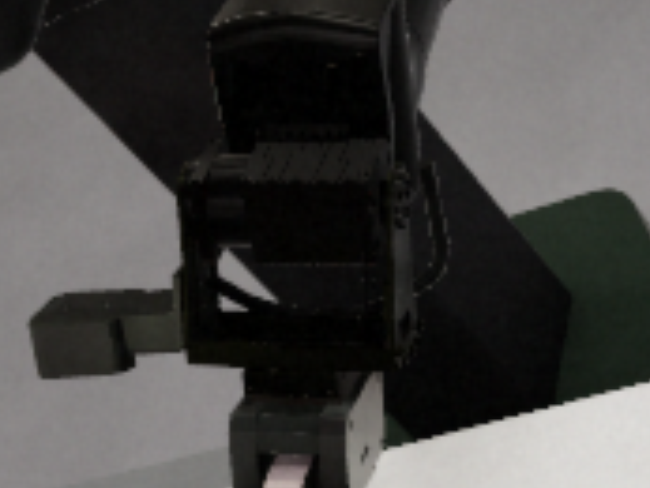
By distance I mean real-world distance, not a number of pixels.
the spot at pixel (554,69) to the spot at pixel (197,287) straight line: 194 cm.
proximity winner the spot at pixel (234,332) vs the spot at pixel (554,69): The spot at pixel (234,332).
sensor-to-spot at pixel (340,185) distance: 76 cm.
